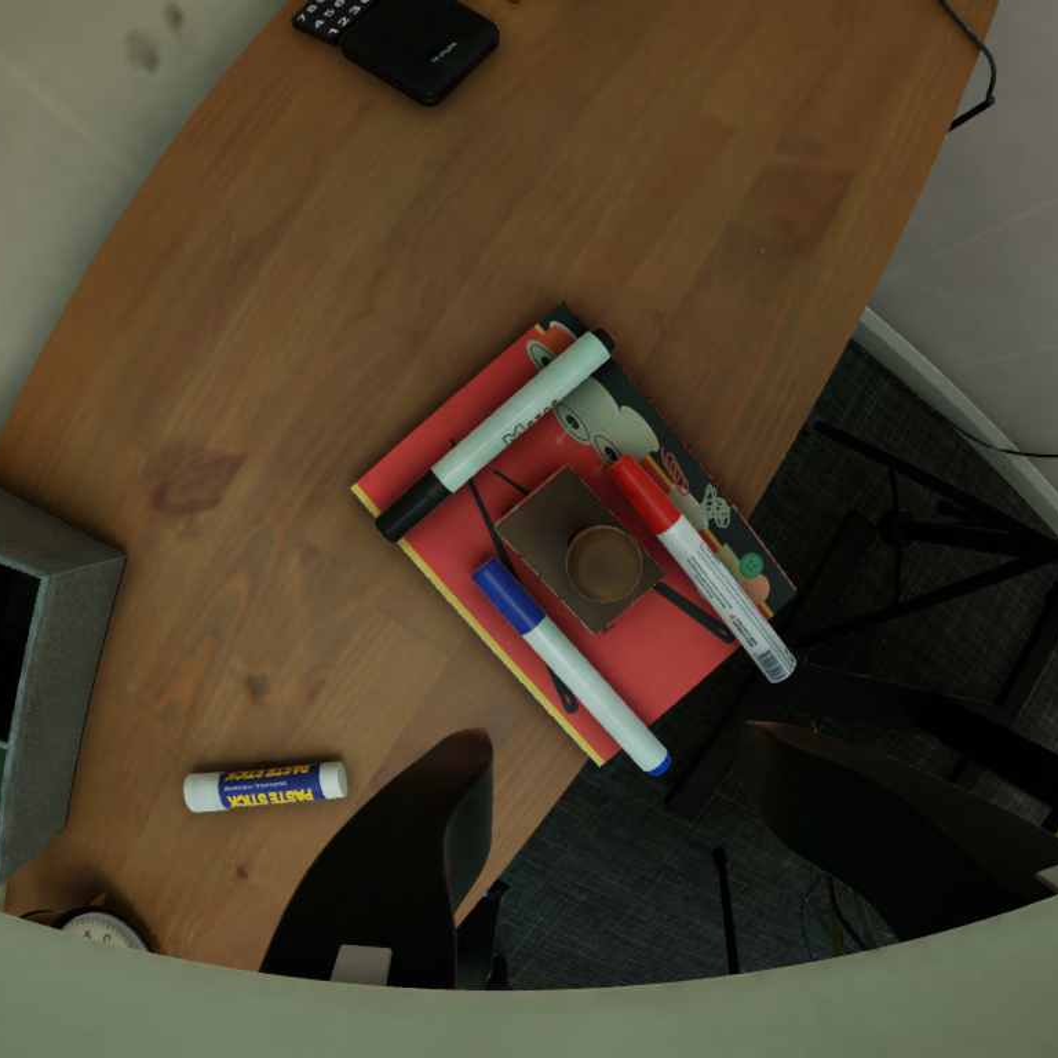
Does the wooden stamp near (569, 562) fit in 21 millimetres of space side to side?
nope
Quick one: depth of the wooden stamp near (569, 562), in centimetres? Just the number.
23.7
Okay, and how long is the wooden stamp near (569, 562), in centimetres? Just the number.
6.4
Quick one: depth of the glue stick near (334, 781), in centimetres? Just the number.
31.1
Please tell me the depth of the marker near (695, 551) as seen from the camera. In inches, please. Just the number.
11.6
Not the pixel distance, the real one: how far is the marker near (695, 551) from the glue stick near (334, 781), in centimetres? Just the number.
19.9
